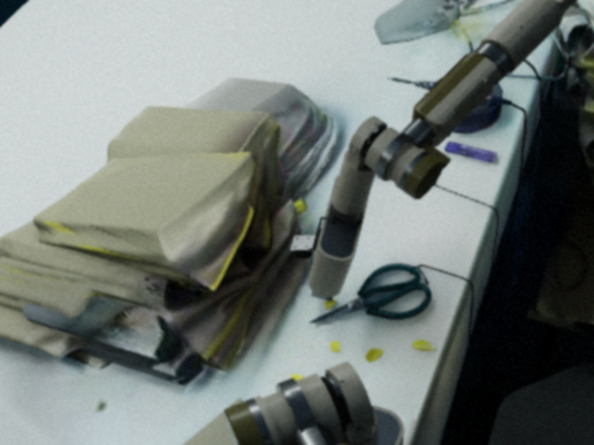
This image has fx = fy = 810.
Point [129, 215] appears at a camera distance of 1.12 metres.
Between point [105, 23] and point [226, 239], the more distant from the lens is point [105, 23].
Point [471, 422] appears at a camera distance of 1.87 metres.
